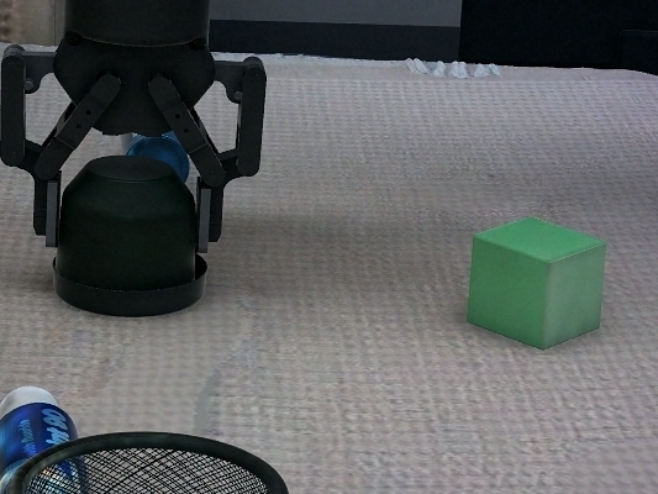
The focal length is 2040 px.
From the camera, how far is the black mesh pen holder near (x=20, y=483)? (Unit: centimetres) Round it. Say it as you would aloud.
sixty-five centimetres
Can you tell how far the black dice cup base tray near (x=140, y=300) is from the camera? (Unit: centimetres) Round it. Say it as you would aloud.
one hundred seven centimetres
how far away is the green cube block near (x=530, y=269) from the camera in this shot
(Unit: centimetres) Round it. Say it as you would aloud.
one hundred five centimetres
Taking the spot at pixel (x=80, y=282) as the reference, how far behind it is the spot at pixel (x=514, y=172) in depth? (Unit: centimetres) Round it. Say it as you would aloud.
twenty-eight centimetres
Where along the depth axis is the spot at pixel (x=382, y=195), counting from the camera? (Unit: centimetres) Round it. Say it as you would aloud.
one hundred twenty-nine centimetres
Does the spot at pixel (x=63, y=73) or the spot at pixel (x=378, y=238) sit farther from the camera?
the spot at pixel (x=378, y=238)
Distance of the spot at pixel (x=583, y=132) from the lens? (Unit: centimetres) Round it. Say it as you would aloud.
one hundred forty-six centimetres
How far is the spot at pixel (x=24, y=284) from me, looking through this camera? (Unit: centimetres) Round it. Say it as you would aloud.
one hundred eleven centimetres
